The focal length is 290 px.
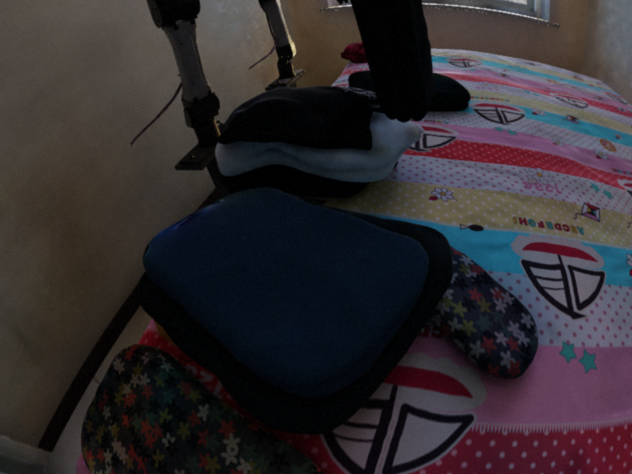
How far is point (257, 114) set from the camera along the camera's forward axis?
0.394 meters

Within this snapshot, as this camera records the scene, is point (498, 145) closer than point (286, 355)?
No

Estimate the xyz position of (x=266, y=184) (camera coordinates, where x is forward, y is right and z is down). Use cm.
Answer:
(51.0, -8.9, -9.4)

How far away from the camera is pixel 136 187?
952 millimetres

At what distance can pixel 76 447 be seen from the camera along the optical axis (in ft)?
1.918

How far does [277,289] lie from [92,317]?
1.001m

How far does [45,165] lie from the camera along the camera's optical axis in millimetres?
584

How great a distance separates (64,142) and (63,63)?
26.3 cm

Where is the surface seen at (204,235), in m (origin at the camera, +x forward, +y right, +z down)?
(0.307, -0.125, -0.001)

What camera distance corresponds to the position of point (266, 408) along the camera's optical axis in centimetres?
21.5

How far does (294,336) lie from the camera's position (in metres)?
0.223

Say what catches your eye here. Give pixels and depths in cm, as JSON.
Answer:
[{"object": "folded dark cardigan", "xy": [397, 82], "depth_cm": 29.1}, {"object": "dark floral garment", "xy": [500, 347], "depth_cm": 24.2}, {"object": "flowered blouse", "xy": [190, 440], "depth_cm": 21.6}]

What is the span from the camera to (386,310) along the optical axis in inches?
8.90

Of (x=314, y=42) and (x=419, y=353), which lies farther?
(x=314, y=42)

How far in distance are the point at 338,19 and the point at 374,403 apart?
2.186m

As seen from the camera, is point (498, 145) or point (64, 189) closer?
point (498, 145)

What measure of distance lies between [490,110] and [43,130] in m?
1.351

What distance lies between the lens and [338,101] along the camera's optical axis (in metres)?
0.406
